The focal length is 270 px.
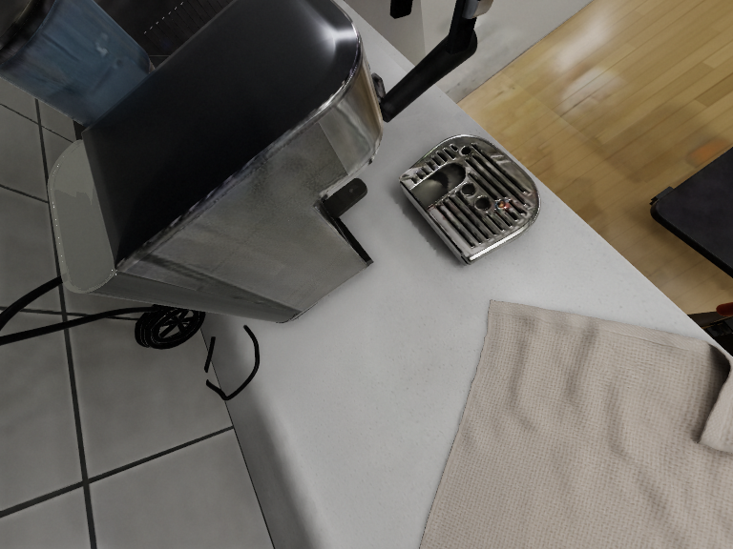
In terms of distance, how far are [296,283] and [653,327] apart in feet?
1.462

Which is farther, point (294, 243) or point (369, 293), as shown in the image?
point (369, 293)

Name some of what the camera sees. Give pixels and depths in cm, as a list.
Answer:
- black round coil (151, 332): 37.7 cm
- espresso machine (248, 236): 24.3 cm
- drip tray grid (528, 193): 37.1 cm
- black cable (44, 288): 25.8 cm

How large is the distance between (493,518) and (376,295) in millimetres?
318

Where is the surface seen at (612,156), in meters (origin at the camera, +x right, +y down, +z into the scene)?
(1.050, -0.504, 1.171)

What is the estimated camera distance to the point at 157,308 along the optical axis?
0.379 meters

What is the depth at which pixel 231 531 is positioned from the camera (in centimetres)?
36.3

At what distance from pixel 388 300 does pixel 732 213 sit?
1.659ft

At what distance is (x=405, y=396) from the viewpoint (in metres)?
0.398

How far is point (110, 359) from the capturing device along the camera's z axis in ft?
1.185

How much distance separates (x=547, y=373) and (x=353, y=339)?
0.269 meters

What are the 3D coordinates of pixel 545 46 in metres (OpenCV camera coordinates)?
(0.902, -1.152, 1.381)

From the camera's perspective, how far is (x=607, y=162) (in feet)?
3.843

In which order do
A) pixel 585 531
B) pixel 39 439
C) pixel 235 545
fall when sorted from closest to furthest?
pixel 39 439, pixel 585 531, pixel 235 545

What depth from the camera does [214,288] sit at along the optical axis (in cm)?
27.5

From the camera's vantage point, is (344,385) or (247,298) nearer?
(247,298)

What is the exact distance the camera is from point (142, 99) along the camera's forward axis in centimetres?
23.1

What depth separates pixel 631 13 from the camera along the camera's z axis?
1.293 metres
